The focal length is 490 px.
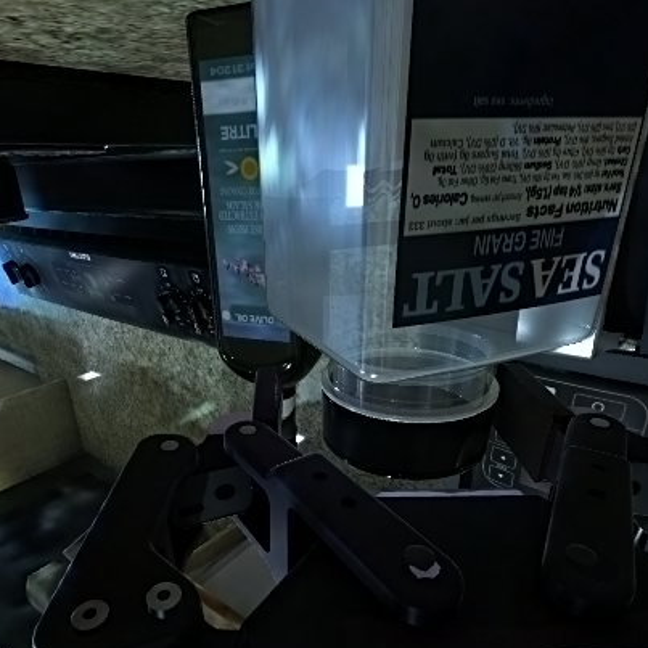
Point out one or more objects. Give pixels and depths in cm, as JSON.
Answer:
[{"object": "container", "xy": [524, 18], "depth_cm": 10.2}]

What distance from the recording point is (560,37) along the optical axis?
4.20 inches

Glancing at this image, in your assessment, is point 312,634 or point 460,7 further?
point 460,7

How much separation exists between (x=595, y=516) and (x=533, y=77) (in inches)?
3.22

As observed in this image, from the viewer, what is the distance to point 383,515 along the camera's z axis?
8.2cm

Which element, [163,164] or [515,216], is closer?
[515,216]

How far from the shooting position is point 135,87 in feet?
1.678

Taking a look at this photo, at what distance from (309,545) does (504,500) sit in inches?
1.60

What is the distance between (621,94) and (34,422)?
139.7cm

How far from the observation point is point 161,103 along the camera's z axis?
0.539 m

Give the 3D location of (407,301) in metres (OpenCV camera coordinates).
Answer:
(0.017, -0.004, 0.109)

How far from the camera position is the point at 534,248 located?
0.390ft

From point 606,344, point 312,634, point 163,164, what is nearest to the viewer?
point 312,634

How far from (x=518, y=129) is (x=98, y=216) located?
87.9 cm

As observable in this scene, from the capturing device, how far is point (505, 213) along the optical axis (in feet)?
0.369

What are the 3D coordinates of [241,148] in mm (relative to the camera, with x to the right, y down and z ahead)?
(-52, -103, 318)

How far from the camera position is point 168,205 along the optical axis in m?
0.722

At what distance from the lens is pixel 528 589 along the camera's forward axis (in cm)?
7.6
